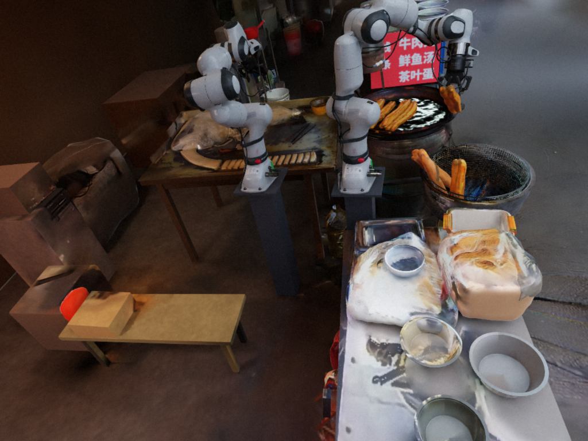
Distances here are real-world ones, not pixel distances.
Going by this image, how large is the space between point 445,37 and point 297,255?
1643 mm

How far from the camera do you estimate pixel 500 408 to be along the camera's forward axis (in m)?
1.093

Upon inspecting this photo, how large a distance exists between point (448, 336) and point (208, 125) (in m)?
1.954

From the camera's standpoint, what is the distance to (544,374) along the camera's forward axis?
107.8cm

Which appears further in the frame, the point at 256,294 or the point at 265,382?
the point at 256,294

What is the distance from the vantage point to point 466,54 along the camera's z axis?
1.611m

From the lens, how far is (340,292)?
7.832 ft

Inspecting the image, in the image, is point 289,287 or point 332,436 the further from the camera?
point 289,287

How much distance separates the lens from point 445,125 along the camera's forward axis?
6.787 feet

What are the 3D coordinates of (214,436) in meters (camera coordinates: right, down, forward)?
(-0.386, 1.046, 1.834)

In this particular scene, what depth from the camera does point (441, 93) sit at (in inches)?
61.29

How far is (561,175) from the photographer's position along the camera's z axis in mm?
2914

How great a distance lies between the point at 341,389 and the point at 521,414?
510 millimetres

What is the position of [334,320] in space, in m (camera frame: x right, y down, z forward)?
(0.239, 0.591, 2.232)

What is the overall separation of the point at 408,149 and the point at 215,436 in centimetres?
178.2

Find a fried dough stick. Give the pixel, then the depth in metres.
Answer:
(451, 101), 1.692 metres

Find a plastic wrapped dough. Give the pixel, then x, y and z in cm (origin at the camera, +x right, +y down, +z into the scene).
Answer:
(207,130), at (-57.4, -59.3, 249.7)

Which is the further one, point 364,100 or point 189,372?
point 189,372

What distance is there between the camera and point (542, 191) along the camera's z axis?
2808mm
